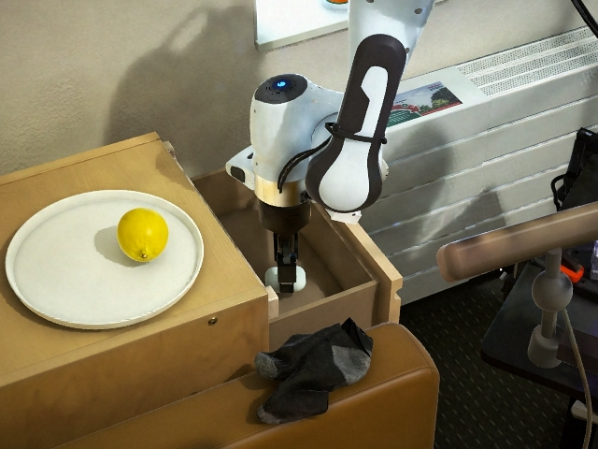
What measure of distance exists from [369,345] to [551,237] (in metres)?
0.606

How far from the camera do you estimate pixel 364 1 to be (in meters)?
1.502

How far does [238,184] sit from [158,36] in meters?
0.266

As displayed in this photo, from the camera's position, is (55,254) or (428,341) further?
(428,341)

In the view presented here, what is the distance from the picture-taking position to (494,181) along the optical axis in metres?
2.328

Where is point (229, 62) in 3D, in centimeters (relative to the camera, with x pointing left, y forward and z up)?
(11.2, 202.9, 26.2)

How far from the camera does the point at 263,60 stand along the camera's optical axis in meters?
2.059

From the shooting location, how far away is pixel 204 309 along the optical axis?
1.627 metres

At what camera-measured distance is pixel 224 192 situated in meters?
2.001

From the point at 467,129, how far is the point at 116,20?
2.197ft

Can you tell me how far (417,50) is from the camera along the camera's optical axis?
2211 millimetres

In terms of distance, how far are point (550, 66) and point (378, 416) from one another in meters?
0.913

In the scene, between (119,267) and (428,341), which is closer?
(119,267)

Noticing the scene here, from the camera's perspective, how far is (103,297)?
1.636 metres

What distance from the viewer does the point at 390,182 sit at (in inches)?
86.38

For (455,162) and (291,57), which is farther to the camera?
(455,162)

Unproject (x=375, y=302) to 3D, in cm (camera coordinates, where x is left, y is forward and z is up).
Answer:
(-11.0, 181.6, -11.3)
